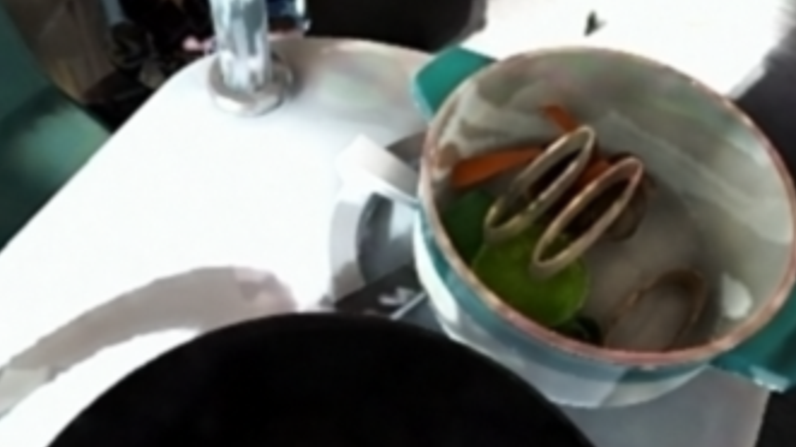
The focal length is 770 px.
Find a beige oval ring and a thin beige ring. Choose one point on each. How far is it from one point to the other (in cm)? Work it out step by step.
Beige oval ring: at (544, 272), depth ~ 26.3 cm
Thin beige ring: at (585, 133), depth ~ 28.5 cm
Gap across the image ~ 5.3 cm
Depth gap = 28.5 - 26.3 = 2.2 cm
Total distance = sqrt(gap across the image**2 + depth gap**2) = sqrt(5.3**2 + 2.2**2) = 5.7 cm
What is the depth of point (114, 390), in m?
0.204
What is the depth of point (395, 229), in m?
0.341
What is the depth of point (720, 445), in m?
0.292
